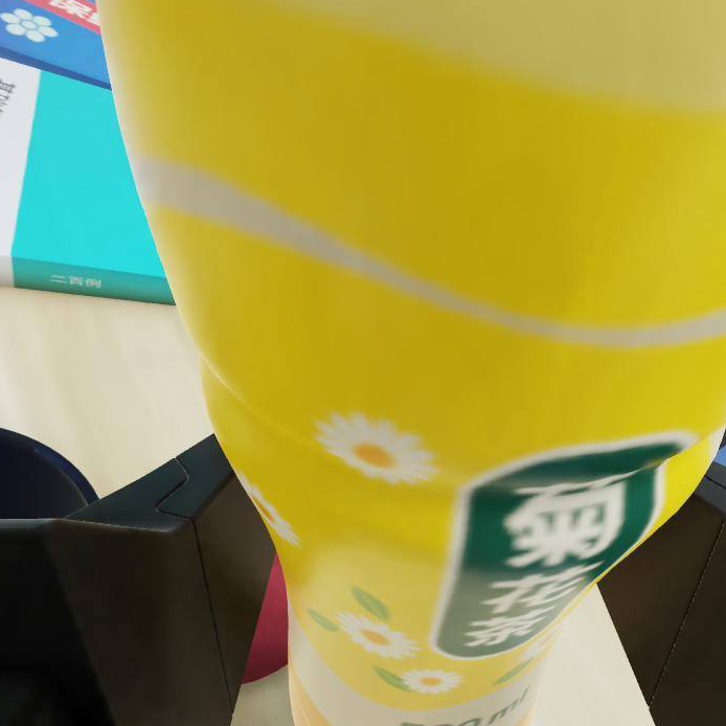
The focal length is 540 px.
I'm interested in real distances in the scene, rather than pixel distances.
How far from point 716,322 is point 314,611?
65 millimetres

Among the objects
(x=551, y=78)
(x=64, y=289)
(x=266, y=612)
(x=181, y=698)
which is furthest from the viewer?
(x=64, y=289)

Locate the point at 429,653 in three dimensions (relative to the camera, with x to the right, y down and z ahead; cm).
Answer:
(0.9, 3.8, 6.6)

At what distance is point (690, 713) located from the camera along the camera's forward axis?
2.60 inches

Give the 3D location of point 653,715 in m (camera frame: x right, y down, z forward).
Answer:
(0.044, 0.053, 0.074)

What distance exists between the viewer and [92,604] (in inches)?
1.73

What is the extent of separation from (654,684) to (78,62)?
484 mm

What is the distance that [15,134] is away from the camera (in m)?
0.337

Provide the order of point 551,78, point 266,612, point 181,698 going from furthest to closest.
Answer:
point 266,612 > point 181,698 > point 551,78

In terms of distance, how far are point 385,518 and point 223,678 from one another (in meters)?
0.047

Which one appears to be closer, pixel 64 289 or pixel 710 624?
pixel 710 624

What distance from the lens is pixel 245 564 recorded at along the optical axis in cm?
7.9

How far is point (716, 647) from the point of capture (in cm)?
6.2

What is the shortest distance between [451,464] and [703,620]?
52 millimetres

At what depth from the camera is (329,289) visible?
0.031 m

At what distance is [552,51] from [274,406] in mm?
29

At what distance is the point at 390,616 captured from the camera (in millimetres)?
60

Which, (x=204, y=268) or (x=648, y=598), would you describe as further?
(x=648, y=598)

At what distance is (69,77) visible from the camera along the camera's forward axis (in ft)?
1.342

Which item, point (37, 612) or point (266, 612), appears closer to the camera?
point (37, 612)

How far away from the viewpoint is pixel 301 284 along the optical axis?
32 mm

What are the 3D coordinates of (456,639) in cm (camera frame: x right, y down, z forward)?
(1.1, 3.4, 6.2)
